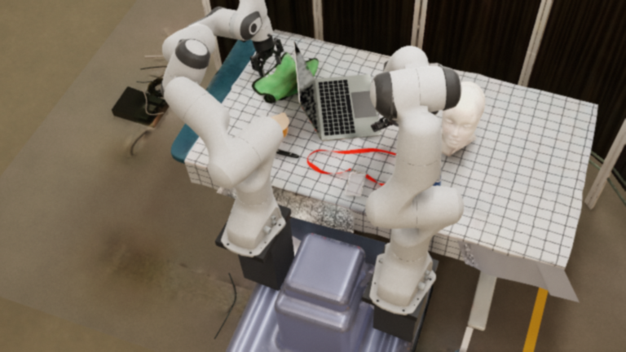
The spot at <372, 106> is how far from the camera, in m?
~2.47 m
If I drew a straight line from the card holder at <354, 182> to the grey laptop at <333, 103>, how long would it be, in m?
~0.36 m
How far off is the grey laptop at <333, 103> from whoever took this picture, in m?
~2.49 m
